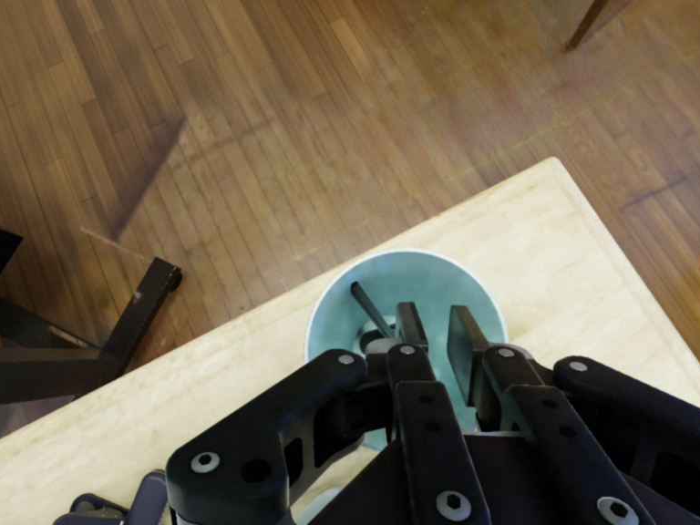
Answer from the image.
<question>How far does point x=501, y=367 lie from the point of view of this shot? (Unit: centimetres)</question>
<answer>11.6cm</answer>
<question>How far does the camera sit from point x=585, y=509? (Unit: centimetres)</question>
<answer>6.8cm</answer>
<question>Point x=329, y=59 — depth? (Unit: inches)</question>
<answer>55.0in</answer>
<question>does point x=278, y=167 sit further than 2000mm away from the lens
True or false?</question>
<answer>false</answer>
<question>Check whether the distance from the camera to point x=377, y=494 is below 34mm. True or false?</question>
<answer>false</answer>
